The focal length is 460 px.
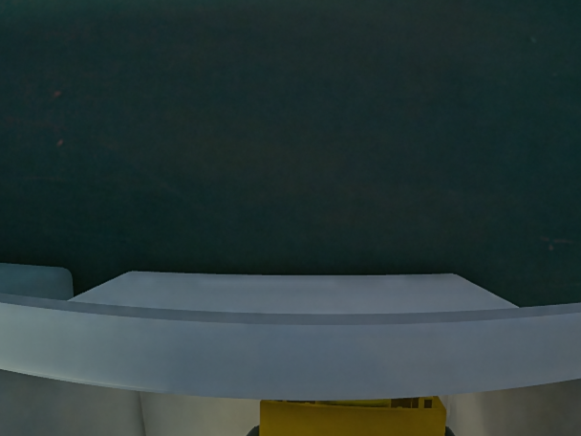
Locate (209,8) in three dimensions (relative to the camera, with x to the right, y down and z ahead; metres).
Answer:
(-0.026, -0.063, 0.129)

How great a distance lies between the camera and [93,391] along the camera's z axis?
0.333 ft

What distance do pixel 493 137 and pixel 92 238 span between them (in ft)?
0.414

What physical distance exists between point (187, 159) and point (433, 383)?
10.0 cm

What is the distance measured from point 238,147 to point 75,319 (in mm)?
85

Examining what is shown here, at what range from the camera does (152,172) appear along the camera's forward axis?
0.132 metres

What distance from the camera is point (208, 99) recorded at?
0.428ft

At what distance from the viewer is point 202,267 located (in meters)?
0.133

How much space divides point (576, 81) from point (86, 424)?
6.81 inches

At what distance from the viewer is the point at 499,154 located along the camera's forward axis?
12.8cm

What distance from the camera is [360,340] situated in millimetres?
52

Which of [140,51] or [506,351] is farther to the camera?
[140,51]

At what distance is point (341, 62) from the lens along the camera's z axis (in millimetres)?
129

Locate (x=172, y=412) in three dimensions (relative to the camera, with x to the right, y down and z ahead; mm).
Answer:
(-38, 60, 132)

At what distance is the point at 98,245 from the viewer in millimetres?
134

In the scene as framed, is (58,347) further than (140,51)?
No

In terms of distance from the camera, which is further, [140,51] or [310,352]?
[140,51]

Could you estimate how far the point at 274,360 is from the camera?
2.08 inches

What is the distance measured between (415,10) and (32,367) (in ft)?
0.434

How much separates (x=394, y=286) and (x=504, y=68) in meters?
0.076

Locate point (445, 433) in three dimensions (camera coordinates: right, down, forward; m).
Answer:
(0.030, 0.044, 0.083)
